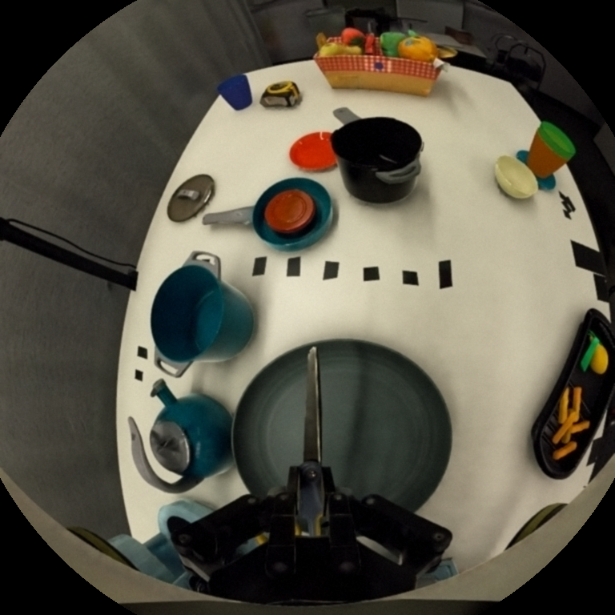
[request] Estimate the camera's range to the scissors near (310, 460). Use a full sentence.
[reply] Looking through the camera, the scissors near (310, 460) is about 15.4 cm away.
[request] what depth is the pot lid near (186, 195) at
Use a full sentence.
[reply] The camera sees the pot lid near (186, 195) at a depth of 37.1 cm.
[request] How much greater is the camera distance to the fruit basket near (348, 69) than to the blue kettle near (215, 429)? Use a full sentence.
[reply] The extra depth of the fruit basket near (348, 69) over the blue kettle near (215, 429) is 7.6 cm.
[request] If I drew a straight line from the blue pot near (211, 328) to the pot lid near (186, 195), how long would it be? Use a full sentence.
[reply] From the blue pot near (211, 328) to the pot lid near (186, 195) it is 25.3 cm.
